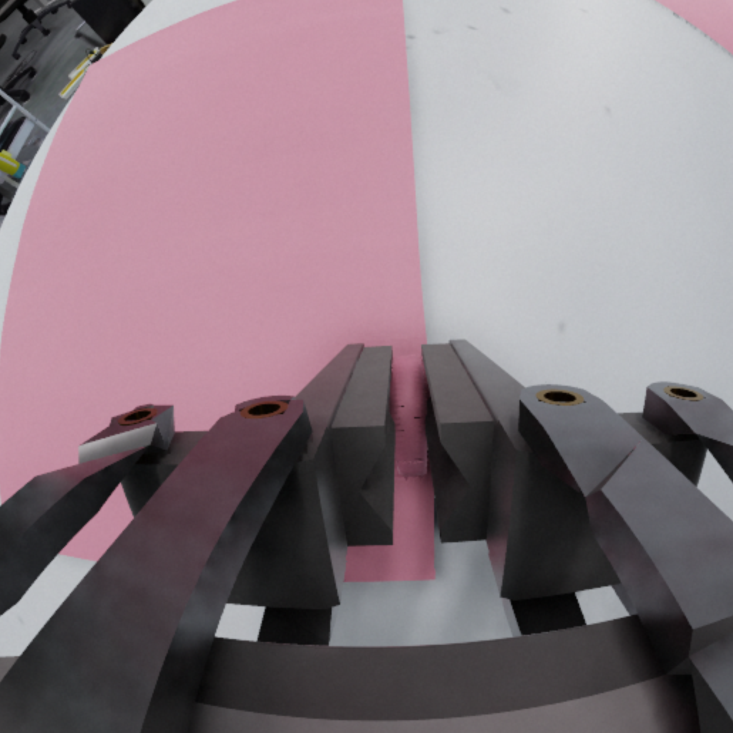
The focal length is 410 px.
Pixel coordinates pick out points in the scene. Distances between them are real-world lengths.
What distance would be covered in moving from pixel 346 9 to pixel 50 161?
180 millimetres

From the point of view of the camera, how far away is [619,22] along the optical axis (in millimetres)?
134

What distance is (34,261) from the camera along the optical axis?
15.7 cm

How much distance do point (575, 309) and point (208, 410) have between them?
0.121 metres

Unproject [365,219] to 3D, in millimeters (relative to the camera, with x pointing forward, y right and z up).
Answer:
(129, -1, 48)

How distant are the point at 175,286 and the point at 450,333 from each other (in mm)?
97

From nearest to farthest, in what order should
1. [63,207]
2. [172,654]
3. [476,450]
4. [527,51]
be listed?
1. [172,654]
2. [476,450]
3. [527,51]
4. [63,207]

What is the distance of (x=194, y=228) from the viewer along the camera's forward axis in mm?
140

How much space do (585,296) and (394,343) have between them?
6.3cm

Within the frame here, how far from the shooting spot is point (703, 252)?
11.1 centimetres

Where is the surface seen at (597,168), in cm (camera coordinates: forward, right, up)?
(12.2, 8.1, 7.6)

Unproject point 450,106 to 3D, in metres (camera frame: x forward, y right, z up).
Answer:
(0.135, 0.029, 0.102)

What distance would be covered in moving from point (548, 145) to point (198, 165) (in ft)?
0.442

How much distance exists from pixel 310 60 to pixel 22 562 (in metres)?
0.196

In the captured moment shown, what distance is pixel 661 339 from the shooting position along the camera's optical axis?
10.9cm

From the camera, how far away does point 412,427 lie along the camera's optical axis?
0.333 ft

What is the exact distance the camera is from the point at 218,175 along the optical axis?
14.2 centimetres

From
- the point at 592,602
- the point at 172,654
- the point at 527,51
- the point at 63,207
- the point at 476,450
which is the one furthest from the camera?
the point at 63,207

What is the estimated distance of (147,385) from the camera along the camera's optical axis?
0.132 meters

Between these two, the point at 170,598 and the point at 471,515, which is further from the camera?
the point at 471,515

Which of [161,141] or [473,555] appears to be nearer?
[473,555]

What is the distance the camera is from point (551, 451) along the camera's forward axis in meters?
0.035

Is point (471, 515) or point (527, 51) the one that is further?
point (527, 51)
